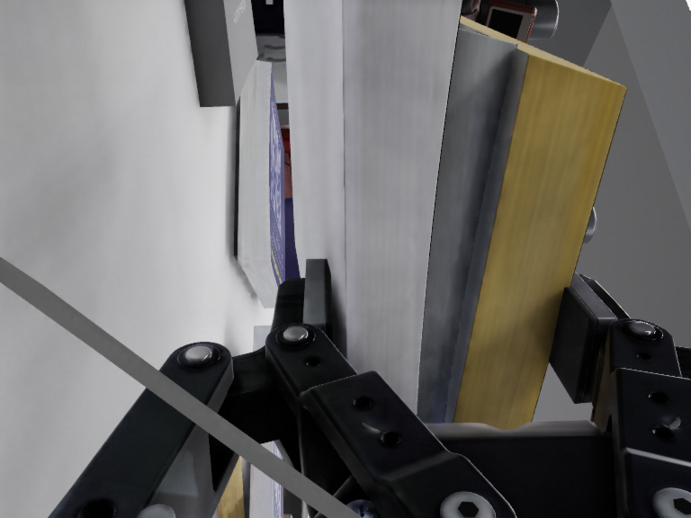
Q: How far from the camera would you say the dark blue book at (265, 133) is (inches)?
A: around 24.9 in
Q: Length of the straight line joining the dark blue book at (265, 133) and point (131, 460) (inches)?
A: around 22.4 in
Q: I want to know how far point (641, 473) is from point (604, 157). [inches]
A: around 2.9 in
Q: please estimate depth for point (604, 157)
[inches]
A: around 5.1 in
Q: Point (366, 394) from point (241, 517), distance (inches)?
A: around 18.0 in
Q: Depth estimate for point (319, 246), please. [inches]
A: around 7.1 in
